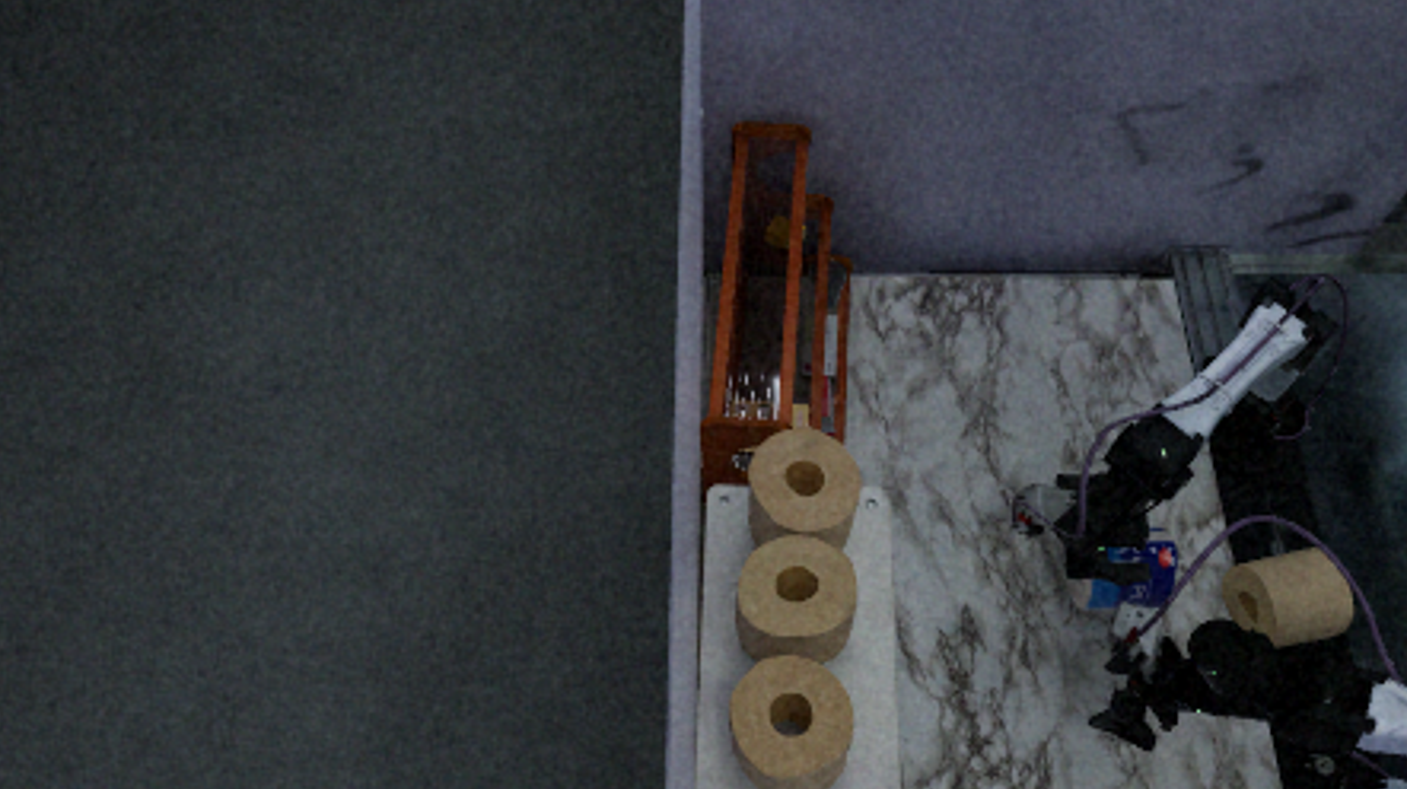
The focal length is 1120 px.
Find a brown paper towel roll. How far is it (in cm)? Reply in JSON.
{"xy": [784, 488], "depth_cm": 110.7}
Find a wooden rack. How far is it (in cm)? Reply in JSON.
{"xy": [784, 351], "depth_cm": 137.3}
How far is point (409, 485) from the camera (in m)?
2.504
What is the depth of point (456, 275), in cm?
276.5
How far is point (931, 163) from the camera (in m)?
1.625
